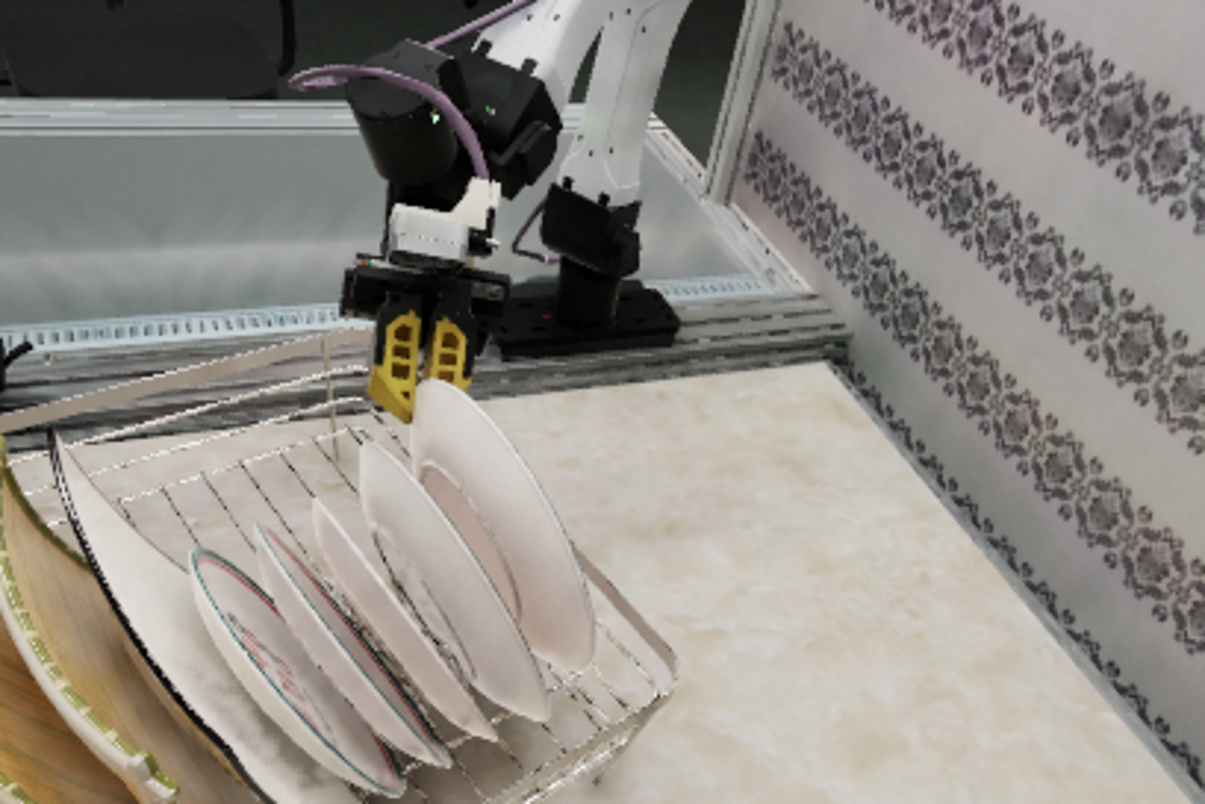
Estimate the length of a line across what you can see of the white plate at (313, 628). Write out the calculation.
Physical size ≈ 14.8 cm
Edges: (256, 546), (429, 762)
Size in pixels = sqrt((429 - 256)^2 + (762 - 546)^2) = 277 px
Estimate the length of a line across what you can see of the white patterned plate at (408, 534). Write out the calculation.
Physical size ≈ 18.7 cm
Edges: (359, 456), (536, 721)
Size in pixels = sqrt((536 - 359)^2 + (721 - 456)^2) = 319 px
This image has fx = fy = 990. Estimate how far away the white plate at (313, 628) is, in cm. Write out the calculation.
Distance from the camera = focal length * physical size / size in pixels = 990 * 14.8 / 277 = 52.9 cm
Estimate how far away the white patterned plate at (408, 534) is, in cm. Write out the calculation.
Distance from the camera = focal length * physical size / size in pixels = 990 * 18.7 / 319 = 58.0 cm
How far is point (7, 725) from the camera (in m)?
0.43
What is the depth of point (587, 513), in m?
0.83
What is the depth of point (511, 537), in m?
0.54
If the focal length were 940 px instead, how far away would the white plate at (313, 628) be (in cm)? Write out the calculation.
Distance from the camera = focal length * physical size / size in pixels = 940 * 14.8 / 277 = 50.2 cm
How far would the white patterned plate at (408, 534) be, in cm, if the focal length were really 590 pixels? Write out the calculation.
Distance from the camera = focal length * physical size / size in pixels = 590 * 18.7 / 319 = 34.6 cm
